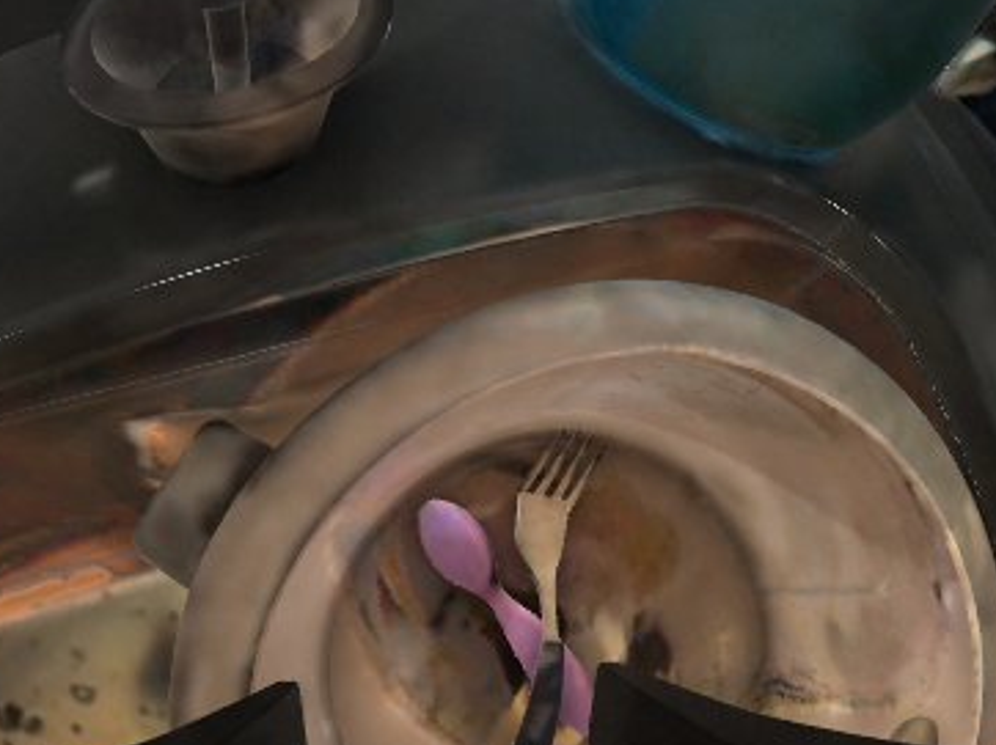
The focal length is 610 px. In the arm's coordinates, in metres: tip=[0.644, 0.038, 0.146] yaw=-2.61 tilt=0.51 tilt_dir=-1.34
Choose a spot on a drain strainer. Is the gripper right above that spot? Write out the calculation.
Drain strainer: at (251, 26)
Spot straight below the gripper: (377, 646)
Offset right in the picture ≈ -0.045 m
Offset up in the picture ≈ 0.138 m
Picture right, in the arm's axes = (cos(yaw), sin(yaw)) = (cos(-2.61), sin(-2.61)) = (-0.862, -0.507)
Picture up, in the arm's axes = (-sin(yaw), cos(yaw)) = (0.507, -0.862)
Move = offset right * picture right + offset up * picture up = -0.045 * (-0.862, -0.507) + 0.138 * (0.507, -0.862) = (0.109, -0.096) m
Target = tip + move = (0.644, 0.038) + (0.109, -0.096) = (0.753, -0.058) m
Length of the move = sqrt(0.109^2 + (-0.096)^2) = 0.145 m
Lined up (within 0.02 m)? 0.145 >= 0.02, so no
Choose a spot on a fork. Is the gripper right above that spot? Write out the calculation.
Fork: at (546, 685)
Spot straight below the gripper: (377, 646)
Offset right in the picture ≈ 0.063 m
Offset up in the picture ≈ -0.015 m
Picture right, in the arm's axes = (cos(yaw), sin(yaw)) = (cos(-2.61), sin(-2.61)) = (-0.862, -0.507)
Picture up, in the arm's axes = (-sin(yaw), cos(yaw)) = (0.507, -0.862)
Move = offset right * picture right + offset up * picture up = 0.063 * (-0.862, -0.507) + (-0.015) * (0.507, -0.862) = (-0.062, -0.019) m
Target = tip + move = (0.644, 0.038) + (-0.062, -0.019) = (0.582, 0.019) m
Length of the move = sqrt((-0.062)^2 + (-0.019)^2) = 0.065 m
Lined up (within 0.02 m)? 0.065 >= 0.02, so no
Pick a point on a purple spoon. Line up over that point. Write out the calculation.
Purple spoon: at (449, 534)
Spot straight below the gripper: (377, 646)
Offset right in the picture ≈ 0.028 m
Offset up in the picture ≈ 0.046 m
Picture right, in the arm's axes = (cos(yaw), sin(yaw)) = (cos(-2.61), sin(-2.61)) = (-0.862, -0.507)
Picture up, in the arm's axes = (-sin(yaw), cos(yaw)) = (0.507, -0.862)
Move = offset right * picture right + offset up * picture up = 0.028 * (-0.862, -0.507) + 0.046 * (0.507, -0.862) = (-0.001, -0.054) m
Target = tip + move = (0.644, 0.038) + (-0.001, -0.054) = (0.643, -0.016) m
Length of the move = sqrt((-0.001)^2 + (-0.054)^2) = 0.054 m
Already lined up (within 0.02 m)? 0.054 >= 0.02, so no
